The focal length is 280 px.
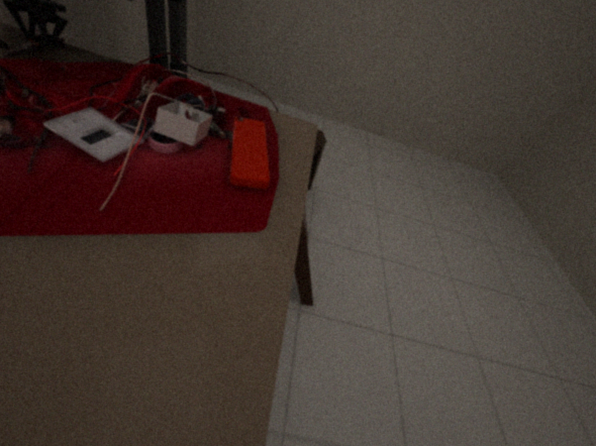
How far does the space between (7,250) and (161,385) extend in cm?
26.0

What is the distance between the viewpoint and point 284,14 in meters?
2.155

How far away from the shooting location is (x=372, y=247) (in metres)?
1.660

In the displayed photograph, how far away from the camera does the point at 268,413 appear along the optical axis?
30.6 cm

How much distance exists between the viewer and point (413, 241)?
1.804 m

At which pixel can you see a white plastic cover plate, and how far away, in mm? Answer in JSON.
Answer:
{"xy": [120, 135], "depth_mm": 507}

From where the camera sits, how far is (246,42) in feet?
7.630

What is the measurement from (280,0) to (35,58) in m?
2.051

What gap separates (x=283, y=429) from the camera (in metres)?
0.952

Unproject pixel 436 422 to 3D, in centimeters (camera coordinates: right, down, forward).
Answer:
(54.2, 77.7, 110.6)

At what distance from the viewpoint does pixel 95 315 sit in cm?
32.1

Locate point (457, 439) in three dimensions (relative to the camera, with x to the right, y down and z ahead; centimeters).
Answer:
(60.8, 82.6, 108.5)

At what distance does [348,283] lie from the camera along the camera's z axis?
4.710 feet

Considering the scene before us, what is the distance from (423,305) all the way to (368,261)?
355 mm

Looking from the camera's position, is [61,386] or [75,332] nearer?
[61,386]

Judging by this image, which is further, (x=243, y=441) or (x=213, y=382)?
(x=213, y=382)

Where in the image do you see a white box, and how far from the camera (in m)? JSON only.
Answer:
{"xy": [176, 116], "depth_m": 0.506}

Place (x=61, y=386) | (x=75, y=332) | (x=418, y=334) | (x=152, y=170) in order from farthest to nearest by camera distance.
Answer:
(x=418, y=334) → (x=152, y=170) → (x=75, y=332) → (x=61, y=386)

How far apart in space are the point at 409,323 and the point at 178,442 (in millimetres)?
1320

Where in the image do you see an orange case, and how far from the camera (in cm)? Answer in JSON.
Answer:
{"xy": [252, 166], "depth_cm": 54.2}
